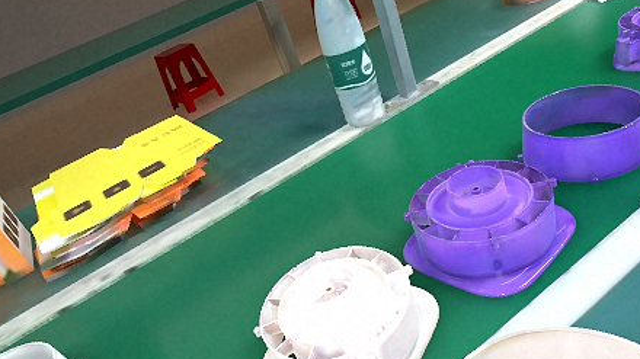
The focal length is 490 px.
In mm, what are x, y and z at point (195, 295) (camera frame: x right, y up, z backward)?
(-137, -129, -544)

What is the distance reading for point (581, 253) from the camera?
409mm

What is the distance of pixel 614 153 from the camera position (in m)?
0.47

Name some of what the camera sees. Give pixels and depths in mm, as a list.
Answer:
- water bottle [358, 67]: 710 mm
- yellow card [124, 179]: 739 mm

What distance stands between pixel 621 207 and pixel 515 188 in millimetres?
97

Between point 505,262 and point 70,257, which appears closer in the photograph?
point 505,262

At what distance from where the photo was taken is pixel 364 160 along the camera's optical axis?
0.68 meters

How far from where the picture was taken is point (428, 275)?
0.45 meters

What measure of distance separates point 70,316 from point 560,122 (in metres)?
0.63

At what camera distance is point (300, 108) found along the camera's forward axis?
93.1 cm

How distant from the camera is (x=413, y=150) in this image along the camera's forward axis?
2.161ft

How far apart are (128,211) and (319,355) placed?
0.44 meters

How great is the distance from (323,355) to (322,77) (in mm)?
766

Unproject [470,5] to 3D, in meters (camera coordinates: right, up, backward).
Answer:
(0.347, 0.401, -1.141)

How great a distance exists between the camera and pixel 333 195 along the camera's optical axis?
62.8 centimetres

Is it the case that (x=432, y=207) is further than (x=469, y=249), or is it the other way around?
(x=432, y=207)

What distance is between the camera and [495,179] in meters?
0.45

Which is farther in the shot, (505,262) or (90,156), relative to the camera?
(90,156)
